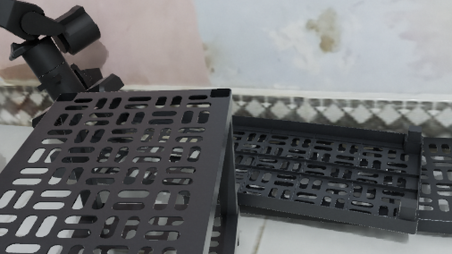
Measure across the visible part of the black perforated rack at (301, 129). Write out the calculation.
Physical span ≈ 24.7 cm
Edge pixels: (247, 170), (420, 180)
Apparent span = √((420 - 247)² + (180 - 170)²) = 173 px
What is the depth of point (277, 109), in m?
0.932
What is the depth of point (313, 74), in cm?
89.3
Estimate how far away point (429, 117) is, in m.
0.860
